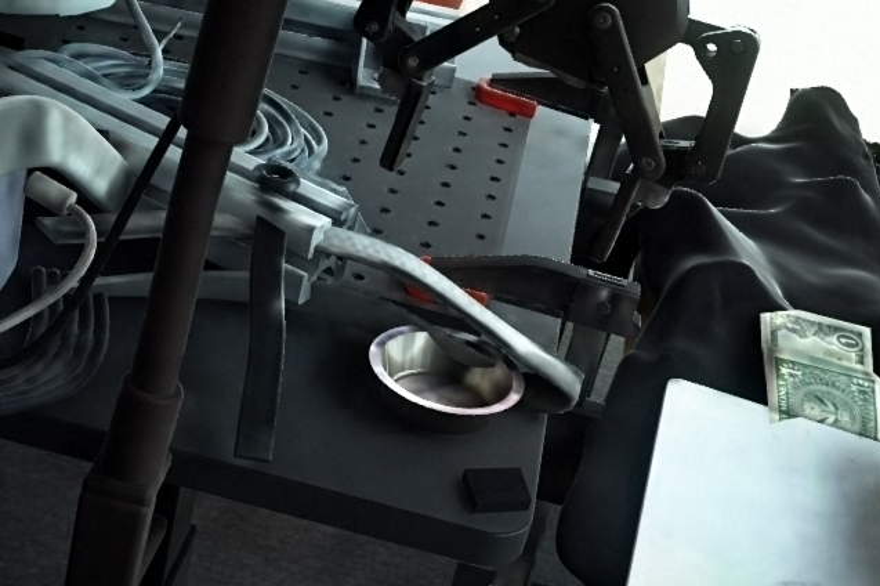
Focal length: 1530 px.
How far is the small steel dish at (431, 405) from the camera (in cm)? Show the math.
True span ≈ 6.4 cm
Edges: (370, 362), (517, 399)
Span in the image = √((517 - 370)² + (399 - 362)²) = 152 px
Distance = focal length × true span / span in the image = 1530 × 6.4 / 152 = 64.4 cm
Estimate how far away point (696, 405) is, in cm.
75.1
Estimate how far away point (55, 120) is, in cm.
58.9
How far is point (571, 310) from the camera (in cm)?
71.3
